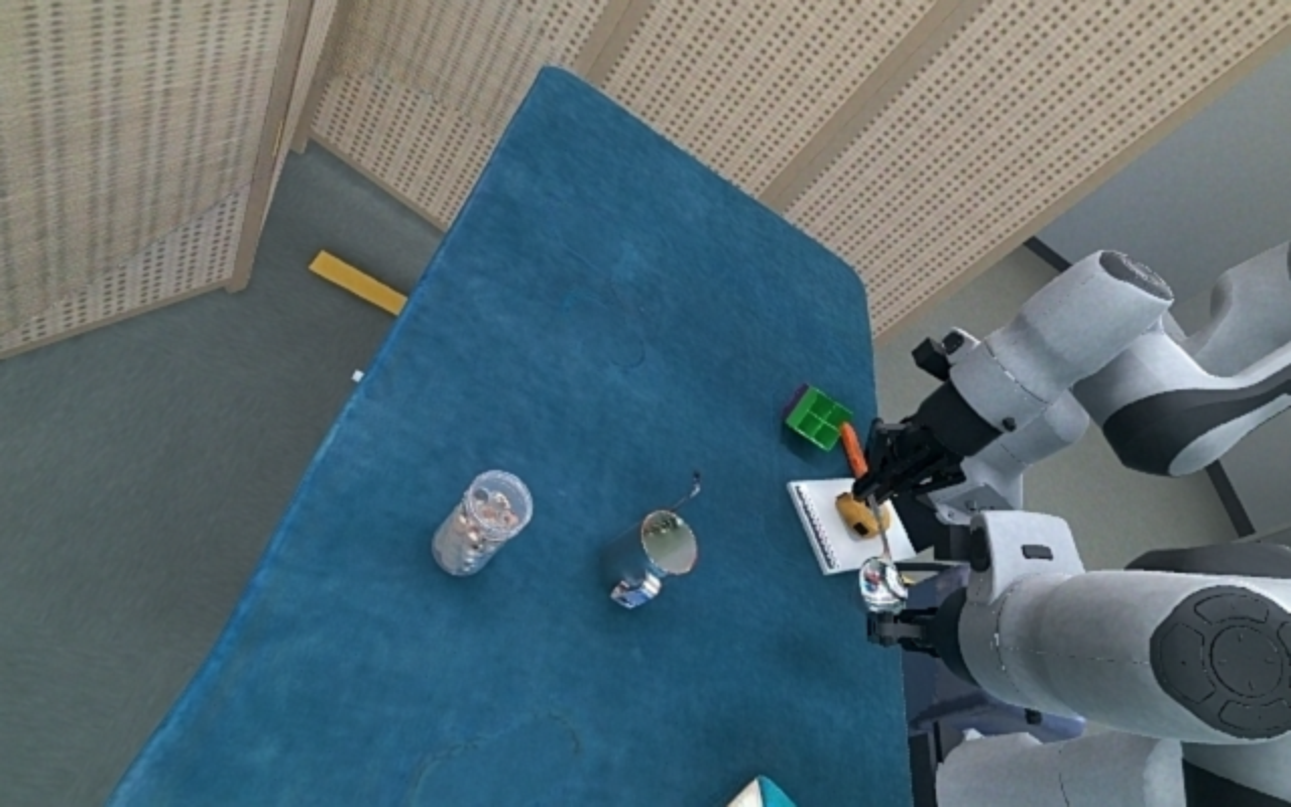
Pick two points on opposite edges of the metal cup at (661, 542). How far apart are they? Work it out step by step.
True span ≈ 6.5 cm
Endpoints: (643, 520), (685, 570)
Span in the image = √((685 − 643)² + (570 − 520)²) = 65 px
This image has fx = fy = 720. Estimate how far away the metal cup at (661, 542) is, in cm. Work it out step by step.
Distance = focal length × true span ÷ span in the image = 720 × 6.5 ÷ 65 = 72.0 cm
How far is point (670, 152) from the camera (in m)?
1.246
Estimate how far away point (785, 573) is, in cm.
85.9
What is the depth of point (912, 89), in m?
1.440
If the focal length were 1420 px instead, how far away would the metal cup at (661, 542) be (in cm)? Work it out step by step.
Distance = focal length × true span ÷ span in the image = 1420 × 6.5 ÷ 65 = 142.0 cm
